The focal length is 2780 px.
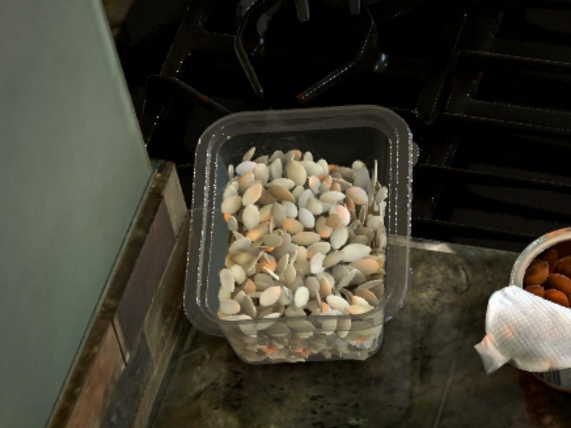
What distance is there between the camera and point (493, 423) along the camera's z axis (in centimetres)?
176.4

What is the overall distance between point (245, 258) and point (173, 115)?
395 mm

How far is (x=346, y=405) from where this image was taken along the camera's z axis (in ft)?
5.869

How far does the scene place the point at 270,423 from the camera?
1789 millimetres

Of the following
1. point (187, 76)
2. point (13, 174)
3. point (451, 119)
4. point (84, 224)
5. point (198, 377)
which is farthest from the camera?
point (187, 76)

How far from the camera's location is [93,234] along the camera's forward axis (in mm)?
1696

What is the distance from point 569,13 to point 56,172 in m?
0.686

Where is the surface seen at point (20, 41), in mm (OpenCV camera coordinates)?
(-148, -96, 1548)

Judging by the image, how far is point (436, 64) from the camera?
2.145 meters

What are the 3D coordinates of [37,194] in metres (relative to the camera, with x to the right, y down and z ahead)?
(-0.143, -0.011, 1.603)

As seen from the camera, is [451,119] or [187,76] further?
[187,76]

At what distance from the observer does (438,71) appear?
2.141 metres

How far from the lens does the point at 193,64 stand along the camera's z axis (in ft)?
7.290

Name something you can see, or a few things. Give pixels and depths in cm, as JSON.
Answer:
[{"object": "grate", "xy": [249, 50], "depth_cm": 217.4}]

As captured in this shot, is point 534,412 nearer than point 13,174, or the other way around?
point 13,174

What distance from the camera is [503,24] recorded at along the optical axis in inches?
86.60

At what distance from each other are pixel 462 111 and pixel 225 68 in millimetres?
212

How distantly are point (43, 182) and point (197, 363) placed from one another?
0.260 metres
